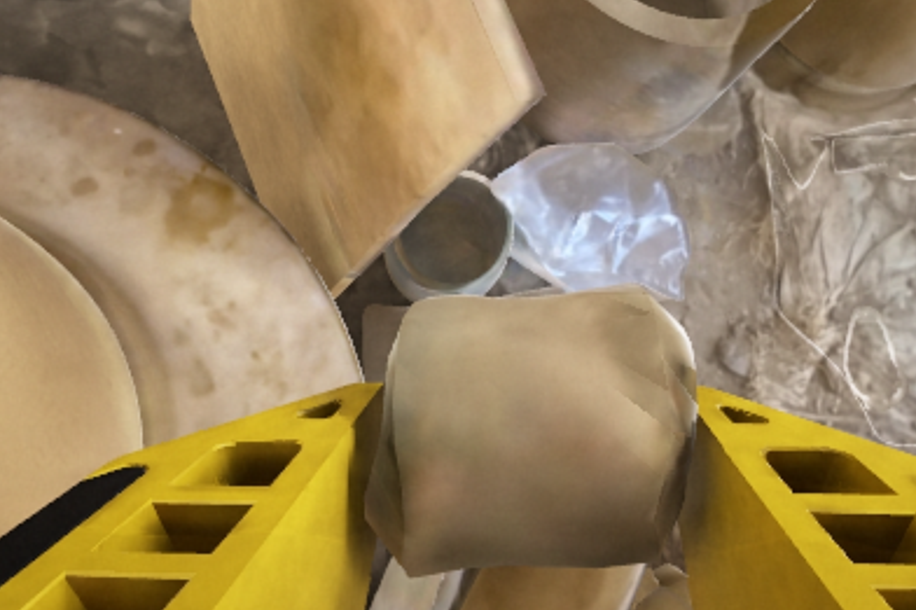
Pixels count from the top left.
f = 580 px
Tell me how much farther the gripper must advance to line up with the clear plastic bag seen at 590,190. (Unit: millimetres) 344 mm.
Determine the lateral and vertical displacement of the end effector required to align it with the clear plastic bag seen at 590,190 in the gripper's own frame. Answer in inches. Right: 1.8 in and down: 4.8 in.
